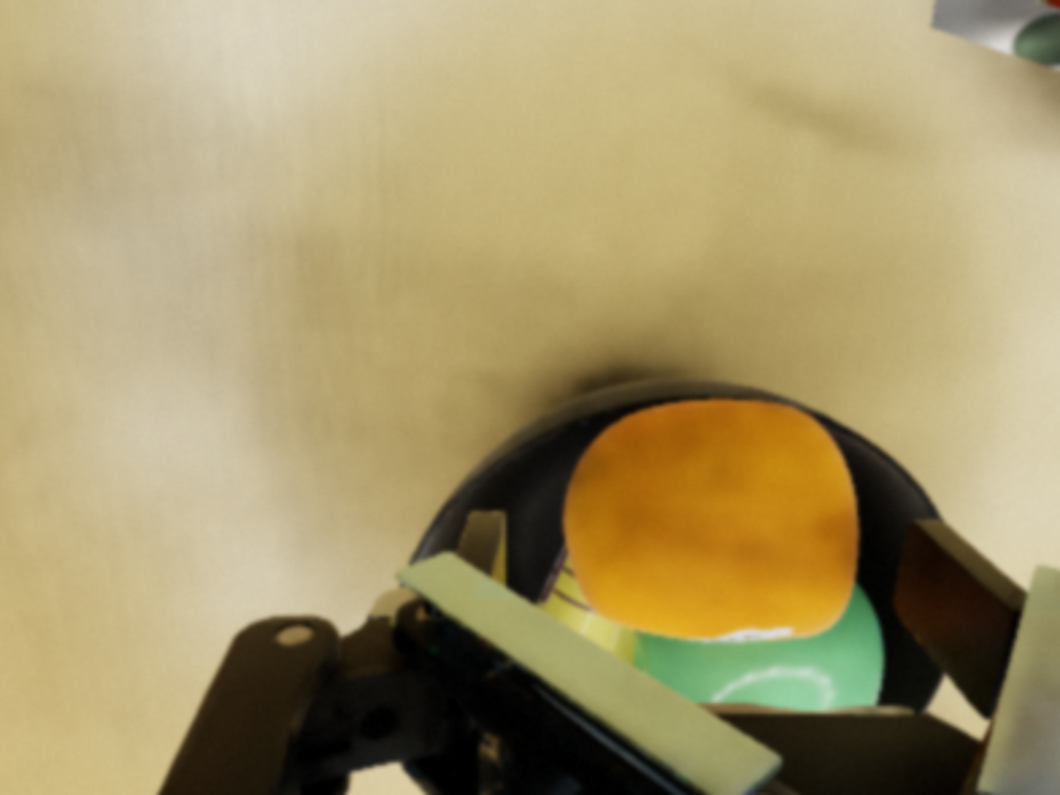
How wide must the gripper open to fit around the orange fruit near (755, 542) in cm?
6.6
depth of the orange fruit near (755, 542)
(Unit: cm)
15.7
